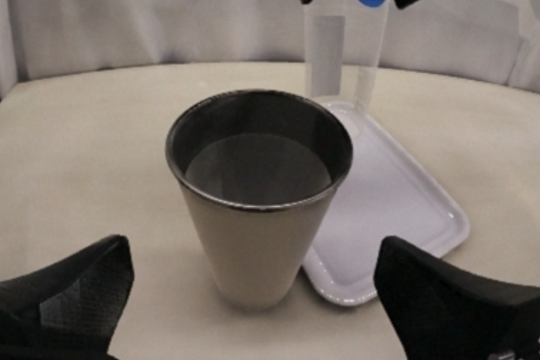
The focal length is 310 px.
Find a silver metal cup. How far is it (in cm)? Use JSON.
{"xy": [247, 217], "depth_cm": 12.4}
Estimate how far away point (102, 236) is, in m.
0.273
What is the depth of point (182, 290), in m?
0.240
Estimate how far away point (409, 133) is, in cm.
39.9
